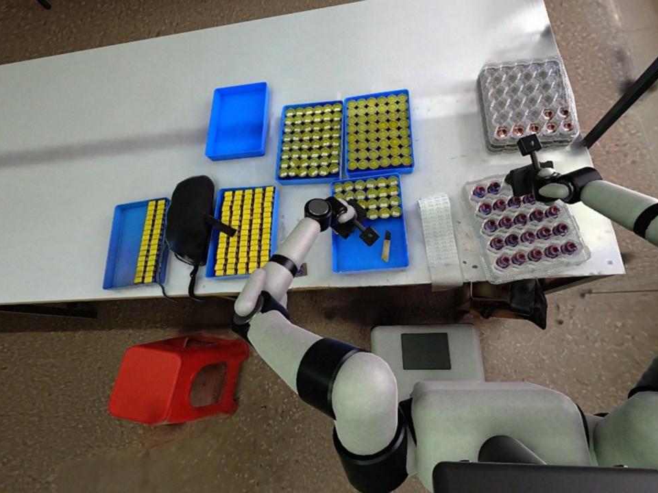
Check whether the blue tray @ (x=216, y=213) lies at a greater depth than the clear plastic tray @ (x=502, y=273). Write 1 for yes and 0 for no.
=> 1
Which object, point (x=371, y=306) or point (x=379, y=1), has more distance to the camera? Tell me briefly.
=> Farther: point (x=371, y=306)
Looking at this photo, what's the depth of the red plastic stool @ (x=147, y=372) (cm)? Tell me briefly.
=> Looks like 130 cm.
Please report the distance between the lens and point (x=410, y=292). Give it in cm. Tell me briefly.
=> About 161 cm.
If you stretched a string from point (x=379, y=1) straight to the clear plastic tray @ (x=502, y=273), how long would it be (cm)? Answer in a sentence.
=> That's roughly 120 cm.
